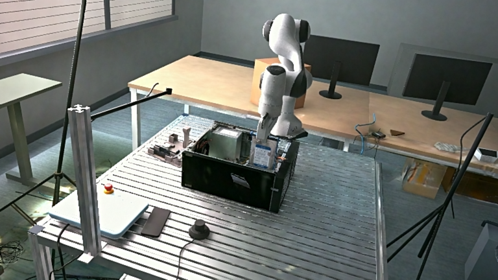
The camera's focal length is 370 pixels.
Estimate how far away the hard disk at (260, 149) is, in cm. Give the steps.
Real size ≈ 10.7 cm
Opposite edges: (251, 148), (276, 153)
Size in pixels = √((276 − 251)² + (153 − 148)²) = 25 px
Distance from the camera = focal length × real size / size in pixels = 370 × 10.7 / 25 = 158.4 cm
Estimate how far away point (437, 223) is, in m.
2.26
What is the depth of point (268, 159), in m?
1.47
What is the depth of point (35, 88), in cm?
255.3
